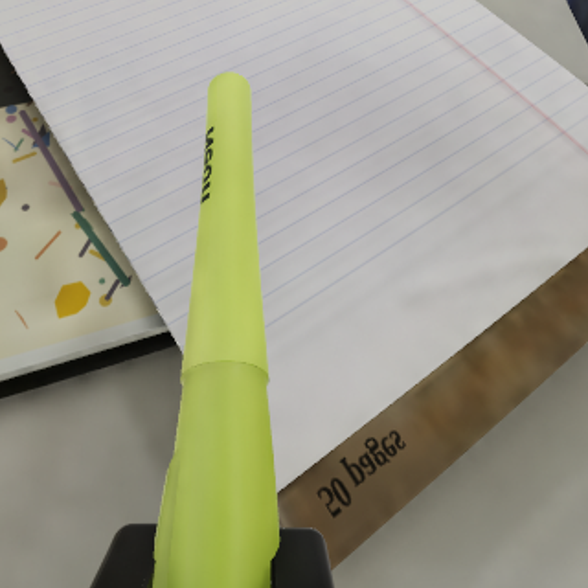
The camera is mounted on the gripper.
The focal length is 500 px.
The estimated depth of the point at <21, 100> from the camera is 19.6 centimeters.
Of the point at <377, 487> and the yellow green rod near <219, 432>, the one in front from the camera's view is the yellow green rod near <219, 432>.
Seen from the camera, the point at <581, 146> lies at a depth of 21.5 centimeters.
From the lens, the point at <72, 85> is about 19.4 centimeters away.
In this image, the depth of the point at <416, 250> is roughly 18.7 centimeters.
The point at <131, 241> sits 17.3 centimeters from the camera.
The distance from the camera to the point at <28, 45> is 19.8 centimeters.
